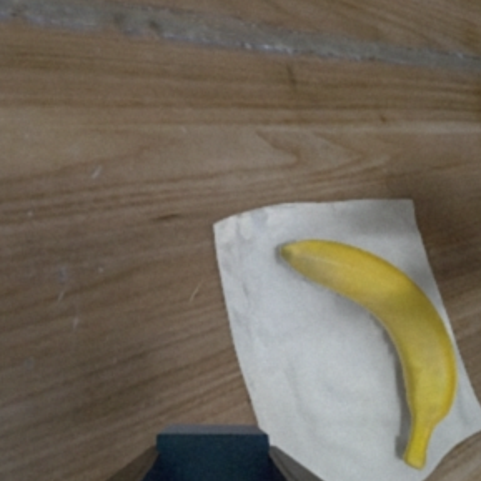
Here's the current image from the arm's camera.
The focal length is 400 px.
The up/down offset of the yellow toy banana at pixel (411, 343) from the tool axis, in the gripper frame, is 90 mm down.
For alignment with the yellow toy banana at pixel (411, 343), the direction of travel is right.
